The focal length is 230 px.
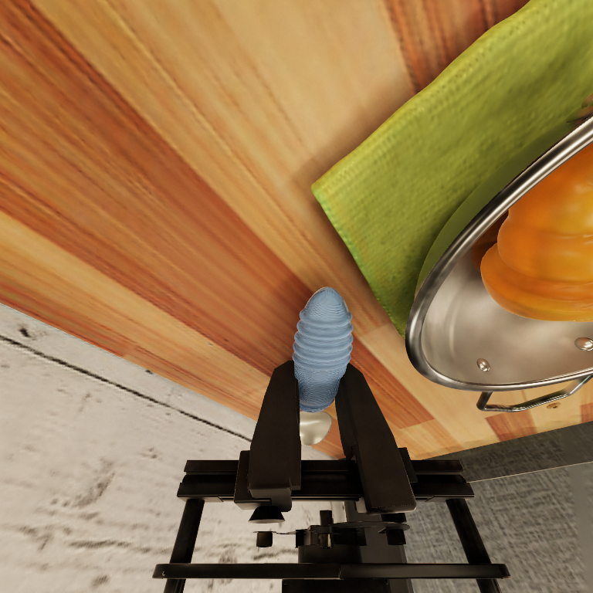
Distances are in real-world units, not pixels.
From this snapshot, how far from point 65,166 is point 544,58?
12.0cm

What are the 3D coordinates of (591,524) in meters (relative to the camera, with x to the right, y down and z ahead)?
(0.228, 0.176, 0.179)

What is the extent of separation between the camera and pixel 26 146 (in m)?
0.065

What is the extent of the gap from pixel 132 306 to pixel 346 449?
11.1 cm

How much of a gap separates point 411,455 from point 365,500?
203 mm

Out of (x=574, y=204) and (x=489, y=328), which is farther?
(x=489, y=328)

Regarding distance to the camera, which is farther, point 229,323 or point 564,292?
point 229,323

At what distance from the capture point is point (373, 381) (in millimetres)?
144

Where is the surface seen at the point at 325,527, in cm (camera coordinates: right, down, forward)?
(0.8, 6.7, 6.7)

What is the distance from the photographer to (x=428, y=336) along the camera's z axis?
0.265 feet

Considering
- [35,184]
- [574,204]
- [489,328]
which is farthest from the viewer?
[489,328]

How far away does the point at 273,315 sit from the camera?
107 millimetres

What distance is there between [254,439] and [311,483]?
0.024 meters

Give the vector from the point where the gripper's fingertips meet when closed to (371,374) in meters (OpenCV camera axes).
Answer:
(0.035, 0.008, 0.023)

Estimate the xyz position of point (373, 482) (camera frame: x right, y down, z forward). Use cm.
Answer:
(2.4, 5.8, 7.2)

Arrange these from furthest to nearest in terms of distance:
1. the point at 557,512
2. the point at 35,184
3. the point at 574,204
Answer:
the point at 557,512, the point at 35,184, the point at 574,204

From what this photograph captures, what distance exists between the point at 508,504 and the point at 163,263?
338 mm

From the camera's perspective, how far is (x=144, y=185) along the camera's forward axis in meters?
0.072

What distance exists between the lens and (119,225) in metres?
0.080

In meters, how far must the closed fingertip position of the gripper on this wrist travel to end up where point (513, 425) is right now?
0.193

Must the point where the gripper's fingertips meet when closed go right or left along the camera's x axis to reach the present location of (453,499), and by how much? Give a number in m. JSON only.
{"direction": "right", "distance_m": 0.042}

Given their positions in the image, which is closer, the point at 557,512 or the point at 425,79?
the point at 425,79

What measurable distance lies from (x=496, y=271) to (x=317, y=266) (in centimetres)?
5.6

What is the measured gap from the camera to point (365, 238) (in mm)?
72

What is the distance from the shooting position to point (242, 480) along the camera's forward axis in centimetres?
7.8

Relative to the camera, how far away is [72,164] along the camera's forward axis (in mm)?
68

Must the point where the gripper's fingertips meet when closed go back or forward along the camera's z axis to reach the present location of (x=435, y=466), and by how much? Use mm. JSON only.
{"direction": "back", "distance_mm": 34}
